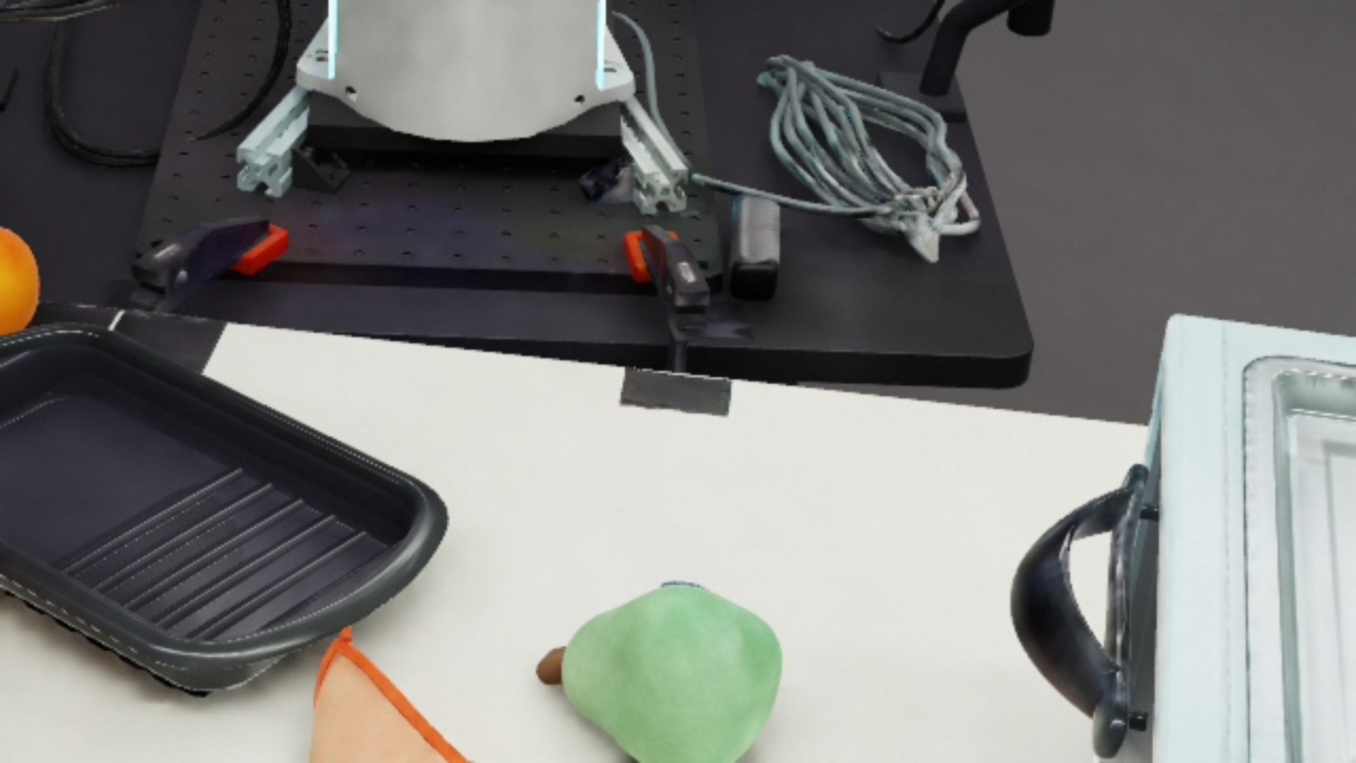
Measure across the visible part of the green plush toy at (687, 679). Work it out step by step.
Actual size: about 7.3 cm
Edge pixels: (605, 612), (758, 737)
Size in the image = sqrt((758 - 605)^2 + (737 - 612)^2) = 198 px
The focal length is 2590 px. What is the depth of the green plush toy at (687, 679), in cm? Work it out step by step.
Distance from the camera = focal length * actual size / size in the image = 2590 * 7.3 / 198 = 95.5 cm
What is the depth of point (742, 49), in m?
1.62
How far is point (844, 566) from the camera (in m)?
1.08
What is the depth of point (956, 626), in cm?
104.9
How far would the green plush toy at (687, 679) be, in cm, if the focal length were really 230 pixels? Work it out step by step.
Distance from the camera = focal length * actual size / size in the image = 230 * 7.3 / 198 = 8.5 cm
